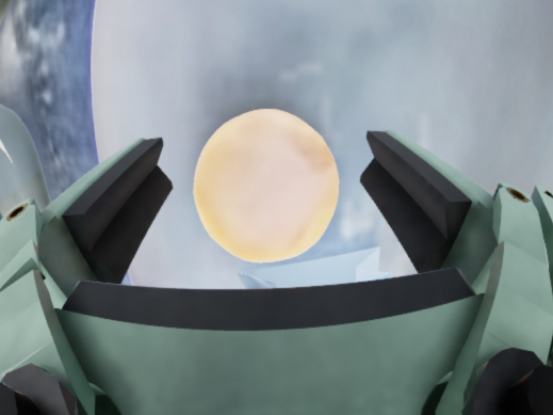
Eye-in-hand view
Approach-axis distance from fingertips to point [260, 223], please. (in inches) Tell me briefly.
Point [260, 223]: 0.8 in.
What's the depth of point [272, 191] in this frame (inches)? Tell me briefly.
That's 5.3 in.
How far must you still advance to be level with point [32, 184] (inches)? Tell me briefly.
0.7 in forward.
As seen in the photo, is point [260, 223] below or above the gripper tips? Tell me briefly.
In the photo, point [260, 223] is below the gripper tips.
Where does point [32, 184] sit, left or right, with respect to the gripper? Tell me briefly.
Left.
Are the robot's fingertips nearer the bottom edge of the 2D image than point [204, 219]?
No.
